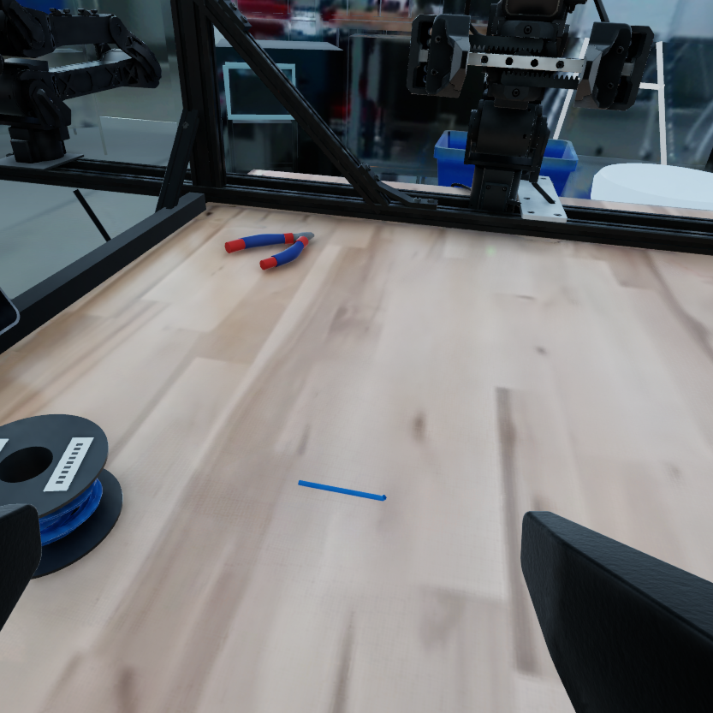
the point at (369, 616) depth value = 22.9 centimetres
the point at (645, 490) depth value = 29.6 centimetres
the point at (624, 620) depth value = 6.0 centimetres
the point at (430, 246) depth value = 58.2 centimetres
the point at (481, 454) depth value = 31.4 centimetres
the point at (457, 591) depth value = 24.1 centimetres
